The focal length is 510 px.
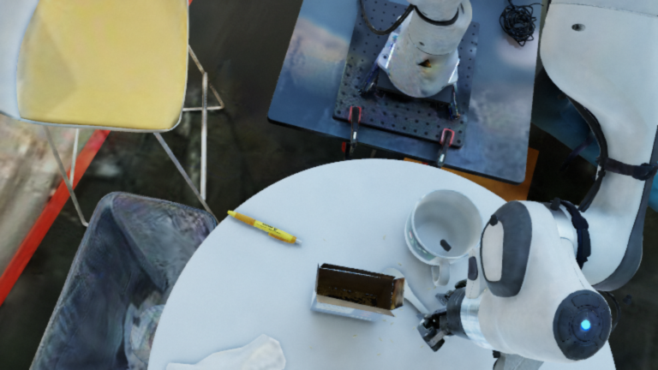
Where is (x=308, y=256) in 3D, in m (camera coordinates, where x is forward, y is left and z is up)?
(0.876, 0.034, -0.122)

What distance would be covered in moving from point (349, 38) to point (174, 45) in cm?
46.9

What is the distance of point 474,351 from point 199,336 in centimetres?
44.7

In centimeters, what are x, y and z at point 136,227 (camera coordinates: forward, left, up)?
(134.5, 50.4, -11.1)

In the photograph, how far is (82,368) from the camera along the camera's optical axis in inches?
48.48

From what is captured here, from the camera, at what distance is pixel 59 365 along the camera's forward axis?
113.1 centimetres

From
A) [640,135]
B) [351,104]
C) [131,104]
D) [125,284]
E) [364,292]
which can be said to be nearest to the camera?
[640,135]

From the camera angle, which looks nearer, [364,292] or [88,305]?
[364,292]

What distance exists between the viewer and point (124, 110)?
1.248 meters

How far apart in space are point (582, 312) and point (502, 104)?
797 mm

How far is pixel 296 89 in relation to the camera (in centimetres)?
118.5

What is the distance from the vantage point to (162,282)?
1.630 metres

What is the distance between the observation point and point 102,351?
51.83 inches

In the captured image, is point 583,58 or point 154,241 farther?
point 154,241

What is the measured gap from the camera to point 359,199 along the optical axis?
923mm

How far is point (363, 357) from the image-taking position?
824mm

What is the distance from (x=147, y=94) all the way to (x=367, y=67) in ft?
1.807
